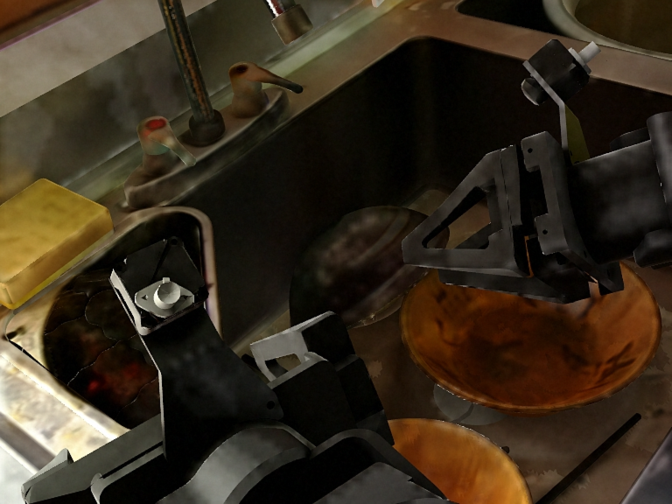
Operator: For this image, determine the depth of the tap handle at x=149, y=133.
A: 0.681m
B: 0.316m
Robot: A
Operator: The rounded triangular basin at x=31, y=319 — depth?
A: 0.610m
B: 0.296m
Robot: A
Operator: whats closer to the camera the curved tap spout at x=204, y=113 or the point at x=347, y=494
A: the curved tap spout at x=204, y=113
B: the point at x=347, y=494
Robot: B
Operator: Work out how far the point at x=671, y=144 is from the camera's viewpoint.
A: 0.432m
B: 0.924m
C: 0.632m
D: 1.351m
Robot: A
